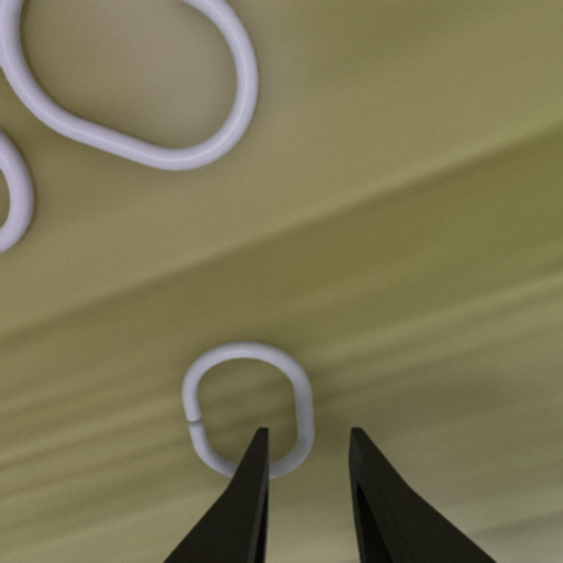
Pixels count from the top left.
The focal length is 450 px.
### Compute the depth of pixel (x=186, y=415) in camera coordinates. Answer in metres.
0.139 m from the camera.

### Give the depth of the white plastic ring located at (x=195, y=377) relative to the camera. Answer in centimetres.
13.2 cm, roughly.

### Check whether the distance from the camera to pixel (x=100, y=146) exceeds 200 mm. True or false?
false

